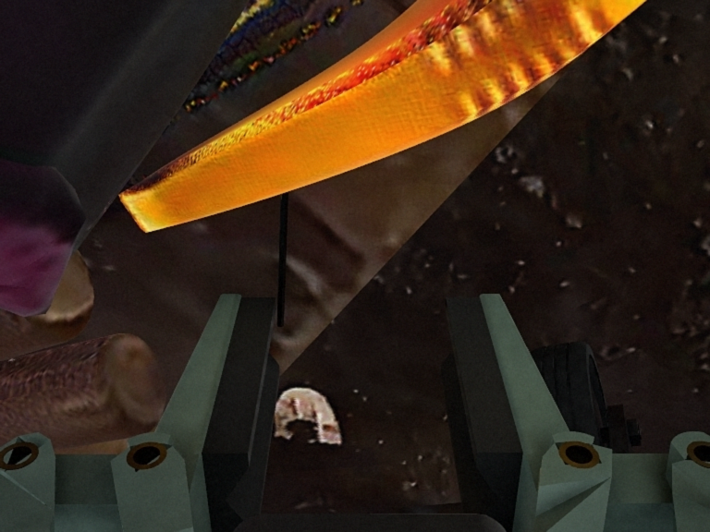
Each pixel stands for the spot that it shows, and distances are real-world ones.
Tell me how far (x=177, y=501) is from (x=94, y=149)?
0.050 meters

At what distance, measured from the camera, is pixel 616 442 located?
1.783ft

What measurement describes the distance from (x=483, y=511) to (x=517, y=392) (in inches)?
0.85

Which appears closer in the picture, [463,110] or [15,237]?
[15,237]

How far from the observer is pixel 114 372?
0.544ft

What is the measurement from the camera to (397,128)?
10.4 centimetres

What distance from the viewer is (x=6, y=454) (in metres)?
0.115

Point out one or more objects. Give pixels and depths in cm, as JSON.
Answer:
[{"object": "thin black rod", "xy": [282, 259], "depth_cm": 15.9}]

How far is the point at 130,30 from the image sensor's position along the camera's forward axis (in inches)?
2.58

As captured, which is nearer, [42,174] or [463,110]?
[42,174]

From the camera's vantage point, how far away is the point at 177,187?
5.22 inches

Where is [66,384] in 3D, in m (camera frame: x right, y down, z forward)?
(-0.062, 0.026, 0.164)

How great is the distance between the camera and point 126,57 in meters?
0.070

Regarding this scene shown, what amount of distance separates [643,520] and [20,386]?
130 millimetres

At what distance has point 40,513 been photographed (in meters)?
0.107

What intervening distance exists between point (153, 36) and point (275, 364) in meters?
0.111

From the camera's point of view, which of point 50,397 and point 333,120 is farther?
point 50,397

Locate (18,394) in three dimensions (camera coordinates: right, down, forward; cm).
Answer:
(-7.4, 2.9, 16.9)
